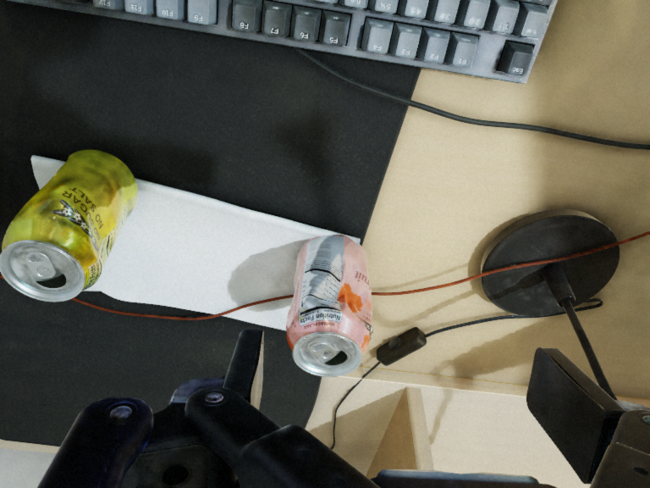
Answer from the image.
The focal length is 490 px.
> depth of the black keyboard cable near (x=533, y=128)
38.4 cm
> Judging from the image, how far is the pink can near (x=322, y=321) from the black keyboard cable near (x=533, y=128)?
22.4 cm
> Find the distance between point (x=329, y=203) and the camera.
43.4 cm
> From the camera, how far is the pink can near (x=322, y=321)?
36.3 cm
> the depth at the black cord switch near (x=411, y=335)?
52.8 cm
> depth from camera for the yellow can near (x=70, y=233)
32.4 cm
> Of point (x=421, y=224) and point (x=559, y=429), which lies nearer to the camera?
point (x=559, y=429)
